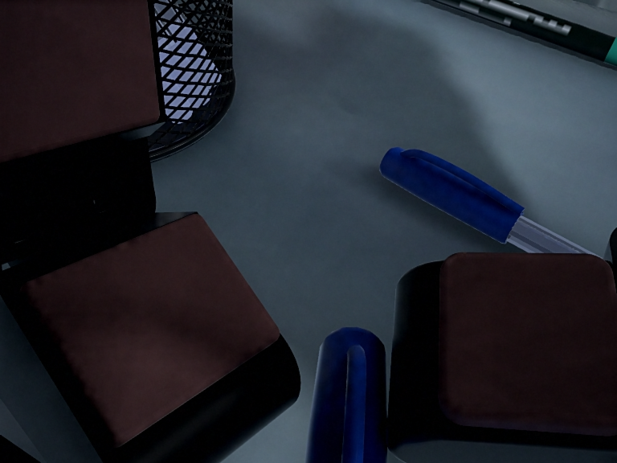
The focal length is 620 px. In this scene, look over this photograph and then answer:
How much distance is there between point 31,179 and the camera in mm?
72

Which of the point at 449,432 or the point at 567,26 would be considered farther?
the point at 567,26

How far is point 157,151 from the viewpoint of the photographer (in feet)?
0.55

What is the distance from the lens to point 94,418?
0.06 meters

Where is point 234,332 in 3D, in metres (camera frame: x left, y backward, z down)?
(0.008, -0.070, 0.012)

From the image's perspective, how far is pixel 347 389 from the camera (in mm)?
74

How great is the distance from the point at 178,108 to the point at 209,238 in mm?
96

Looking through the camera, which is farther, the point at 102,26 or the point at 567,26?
the point at 567,26

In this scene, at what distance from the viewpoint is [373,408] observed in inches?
3.01

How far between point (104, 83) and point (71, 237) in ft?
0.07

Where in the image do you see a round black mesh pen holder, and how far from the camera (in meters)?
[173, 141], 0.172 meters

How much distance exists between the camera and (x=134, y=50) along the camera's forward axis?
70 mm

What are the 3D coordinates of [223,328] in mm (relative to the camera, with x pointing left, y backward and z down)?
(10, -70, 11)

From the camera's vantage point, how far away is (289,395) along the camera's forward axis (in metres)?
0.08

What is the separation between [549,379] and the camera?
0.220 ft

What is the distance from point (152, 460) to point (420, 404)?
31 mm

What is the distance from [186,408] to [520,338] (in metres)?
0.04
